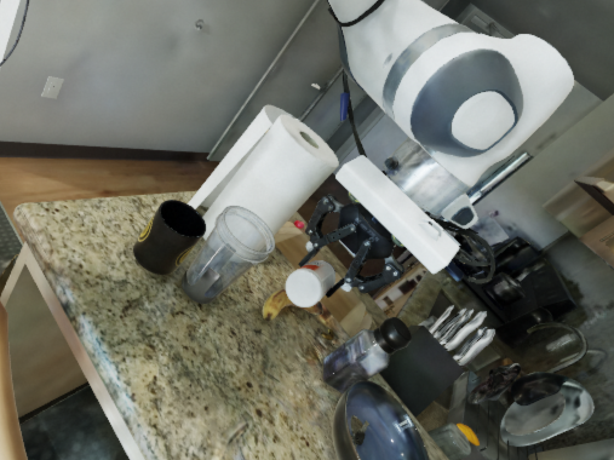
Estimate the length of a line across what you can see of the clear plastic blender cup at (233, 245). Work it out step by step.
Real span ≈ 17.7 cm
Edge pixels: (189, 297), (260, 216)
Span in the image = √((260 − 189)² + (297 − 216)²) = 108 px
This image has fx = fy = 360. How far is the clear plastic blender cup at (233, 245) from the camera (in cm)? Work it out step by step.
Depth = focal length × real span ÷ span in the image = 360 × 17.7 ÷ 108 = 59.0 cm
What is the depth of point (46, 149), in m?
1.942
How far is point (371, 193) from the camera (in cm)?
34.8
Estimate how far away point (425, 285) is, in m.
1.696
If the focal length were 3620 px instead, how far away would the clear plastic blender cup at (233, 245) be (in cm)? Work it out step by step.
Depth = focal length × real span ÷ span in the image = 3620 × 17.7 ÷ 108 = 593.3 cm
